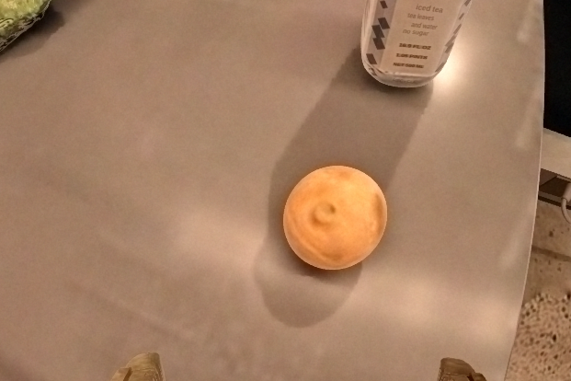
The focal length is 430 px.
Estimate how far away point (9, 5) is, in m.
0.295
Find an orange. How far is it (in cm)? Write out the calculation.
Position in the image: (318, 217)
Edge pixels: (335, 165), (335, 269)
Apparent size = 269 - 165 = 104 px
Real size ≈ 5.5 cm
Depth = focal length * real size / apparent size = 430 * 5.5 / 104 = 22.7 cm
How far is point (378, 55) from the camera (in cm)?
27.2
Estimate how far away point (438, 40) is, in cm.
24.6
